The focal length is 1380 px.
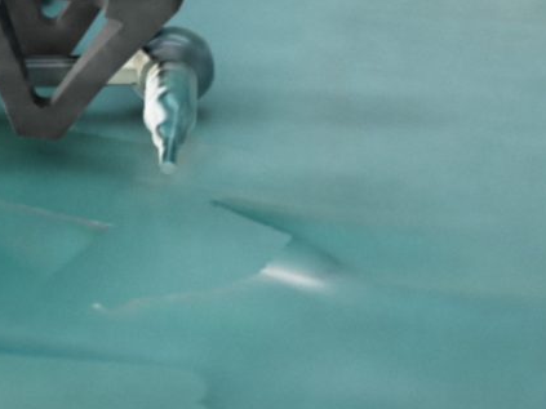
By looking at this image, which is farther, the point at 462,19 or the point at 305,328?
the point at 462,19

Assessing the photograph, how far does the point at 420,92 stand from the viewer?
19.81 inches

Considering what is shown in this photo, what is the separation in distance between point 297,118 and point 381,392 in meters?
0.165

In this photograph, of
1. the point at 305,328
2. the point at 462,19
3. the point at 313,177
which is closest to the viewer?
the point at 305,328

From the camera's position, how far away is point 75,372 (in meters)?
0.334

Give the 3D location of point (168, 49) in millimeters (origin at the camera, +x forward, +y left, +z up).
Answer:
(460, 35, 52)

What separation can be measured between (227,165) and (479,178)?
80mm

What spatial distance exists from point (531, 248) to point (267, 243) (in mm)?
76

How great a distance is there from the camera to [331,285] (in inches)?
14.76

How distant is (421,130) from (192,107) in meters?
0.080

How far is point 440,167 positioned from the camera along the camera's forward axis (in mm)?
446

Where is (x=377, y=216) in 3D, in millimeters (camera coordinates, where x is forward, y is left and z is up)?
(413, -31, -3)

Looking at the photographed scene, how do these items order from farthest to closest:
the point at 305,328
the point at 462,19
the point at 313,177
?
the point at 462,19, the point at 313,177, the point at 305,328

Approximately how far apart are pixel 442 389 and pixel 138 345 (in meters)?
0.075

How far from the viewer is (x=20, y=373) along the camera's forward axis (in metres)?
0.332

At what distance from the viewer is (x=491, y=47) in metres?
0.550

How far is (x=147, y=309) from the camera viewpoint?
0.361 metres

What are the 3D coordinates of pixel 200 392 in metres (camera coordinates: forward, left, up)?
(0.328, 0.017, -0.044)

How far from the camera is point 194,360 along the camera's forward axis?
340mm

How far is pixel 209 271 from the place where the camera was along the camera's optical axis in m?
0.379

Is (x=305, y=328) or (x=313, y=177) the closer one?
(x=305, y=328)

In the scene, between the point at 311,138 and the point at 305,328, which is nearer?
the point at 305,328

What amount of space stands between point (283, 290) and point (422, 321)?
0.127 feet
